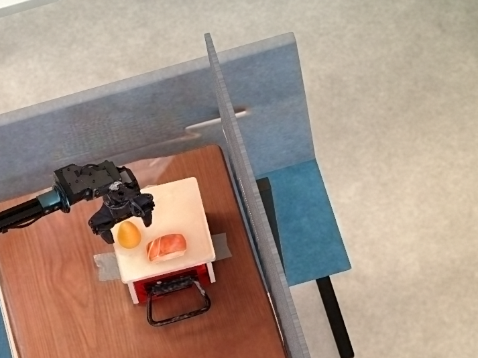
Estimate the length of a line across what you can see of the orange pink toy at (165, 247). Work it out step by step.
Physical size: about 6.0 cm
Opposite edges: (146, 253), (185, 242)
Size in pixels = sqrt((185 - 146)^2 + (253 - 242)^2) = 41 px
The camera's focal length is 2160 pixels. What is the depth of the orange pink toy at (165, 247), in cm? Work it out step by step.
Distance from the camera = focal length * physical size / size in pixels = 2160 * 6.0 / 41 = 316.1 cm
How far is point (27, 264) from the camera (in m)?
3.360
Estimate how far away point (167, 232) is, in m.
3.241
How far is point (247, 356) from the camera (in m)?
3.245
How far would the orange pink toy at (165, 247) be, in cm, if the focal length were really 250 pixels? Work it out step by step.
Distance from the camera = focal length * physical size / size in pixels = 250 * 6.0 / 41 = 36.6 cm
